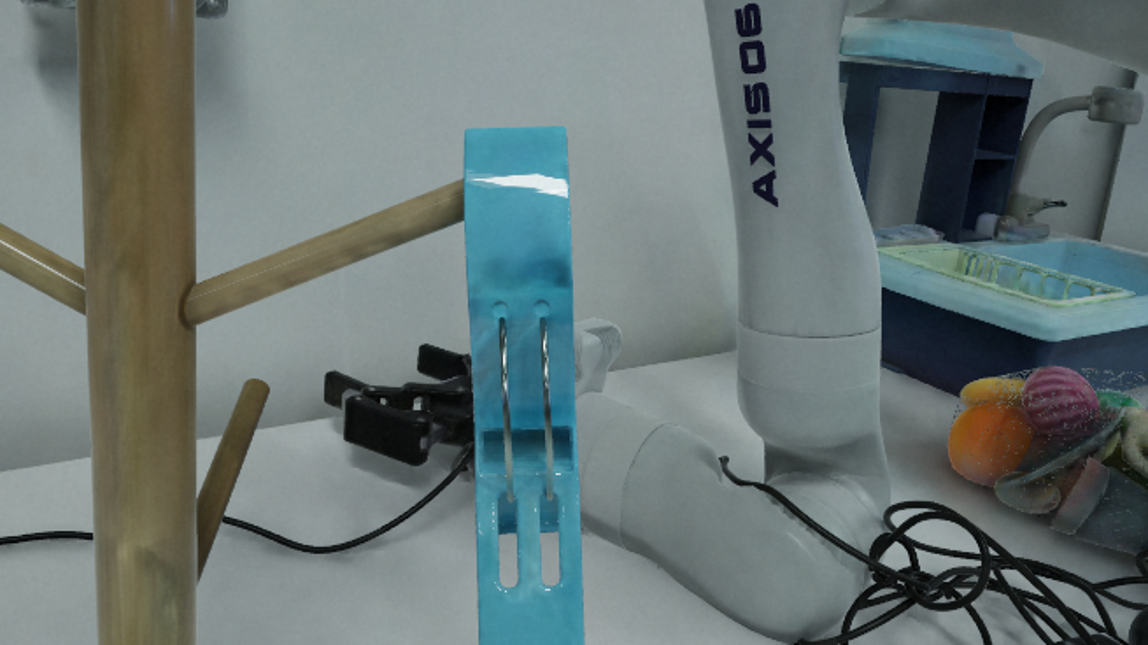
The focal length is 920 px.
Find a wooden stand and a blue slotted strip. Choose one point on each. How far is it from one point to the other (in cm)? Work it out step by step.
Wooden stand: pixel (149, 381), depth: about 20.2 cm
Blue slotted strip: pixel (544, 474), depth: about 19.9 cm
Difference in the image plane: about 8.9 cm
Depth difference = 20.2 - 19.9 = 0.3 cm
Straight-line distance = sqrt(difference in the image plane^2 + depth difference^2) = sqrt(8.9^2 + 0.3^2) = 8.9 cm
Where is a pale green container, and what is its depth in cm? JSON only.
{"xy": [942, 260], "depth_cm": 92.7}
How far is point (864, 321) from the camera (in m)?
0.437
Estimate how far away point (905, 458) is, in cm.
68.7
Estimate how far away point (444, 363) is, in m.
0.674
